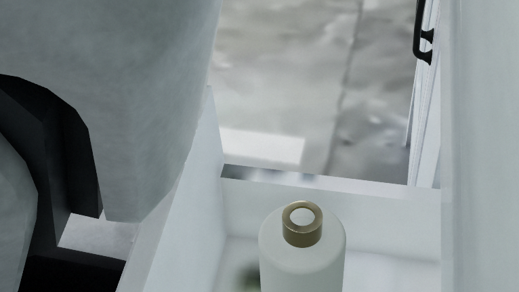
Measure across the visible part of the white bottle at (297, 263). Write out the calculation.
Physical size ≈ 6.3 cm
Edges: (259, 263), (344, 263)
Apparent size = 344 − 259 = 85 px
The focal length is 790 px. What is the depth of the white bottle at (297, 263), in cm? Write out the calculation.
Distance from the camera = focal length × physical size ÷ apparent size = 790 × 6.3 ÷ 85 = 58.6 cm
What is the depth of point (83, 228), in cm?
86.8
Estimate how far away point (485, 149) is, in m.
0.354
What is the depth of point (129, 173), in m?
0.363
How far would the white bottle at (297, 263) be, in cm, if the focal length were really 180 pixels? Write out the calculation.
Distance from the camera = focal length × physical size ÷ apparent size = 180 × 6.3 ÷ 85 = 13.3 cm
